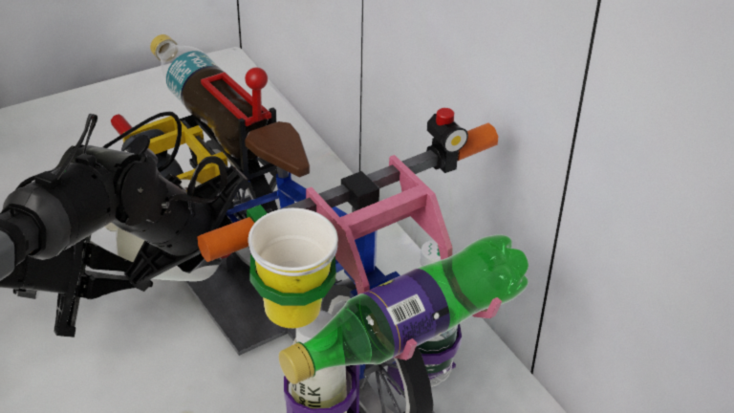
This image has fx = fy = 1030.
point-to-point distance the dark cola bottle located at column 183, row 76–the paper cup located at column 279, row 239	37 centimeters
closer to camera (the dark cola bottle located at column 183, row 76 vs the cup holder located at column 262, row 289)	The cup holder
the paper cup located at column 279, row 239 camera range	89 centimeters
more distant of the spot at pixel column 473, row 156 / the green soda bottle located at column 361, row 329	The spot at pixel column 473, row 156
